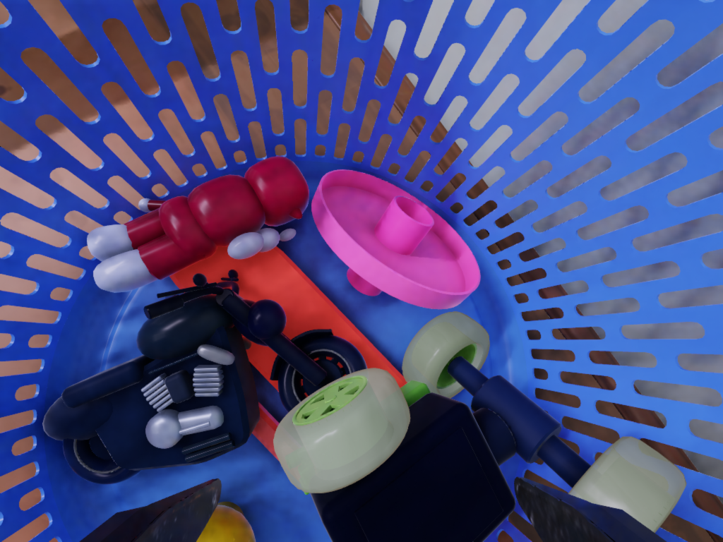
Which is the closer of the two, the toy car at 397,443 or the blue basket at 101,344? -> The toy car.
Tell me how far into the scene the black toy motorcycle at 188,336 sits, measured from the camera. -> 207 mm.
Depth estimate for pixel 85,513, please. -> 236 mm.
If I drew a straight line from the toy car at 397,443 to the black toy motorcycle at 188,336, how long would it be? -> 137 mm.
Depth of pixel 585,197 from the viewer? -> 215 mm.
